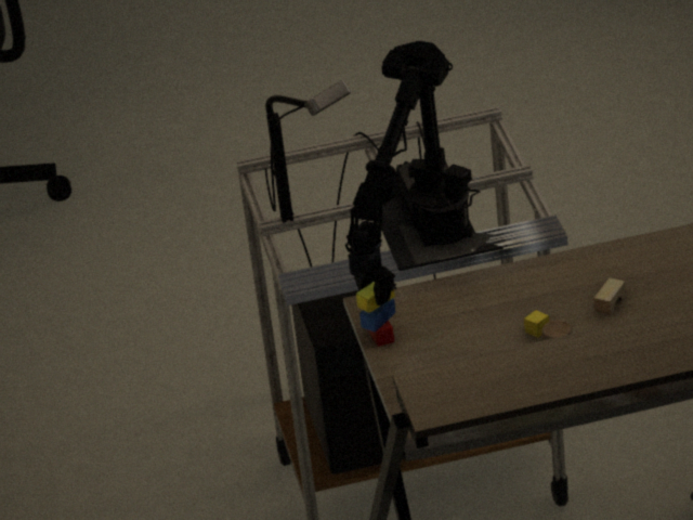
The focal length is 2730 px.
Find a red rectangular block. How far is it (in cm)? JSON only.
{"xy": [386, 338], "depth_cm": 451.4}
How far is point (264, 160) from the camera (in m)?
5.007
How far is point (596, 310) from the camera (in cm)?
453.5
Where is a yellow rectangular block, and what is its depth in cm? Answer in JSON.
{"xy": [364, 303], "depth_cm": 447.6}
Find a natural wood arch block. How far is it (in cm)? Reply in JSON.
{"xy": [604, 295], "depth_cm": 452.5}
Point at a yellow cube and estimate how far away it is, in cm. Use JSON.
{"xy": [532, 325], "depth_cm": 448.9}
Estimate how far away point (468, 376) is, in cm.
421.9
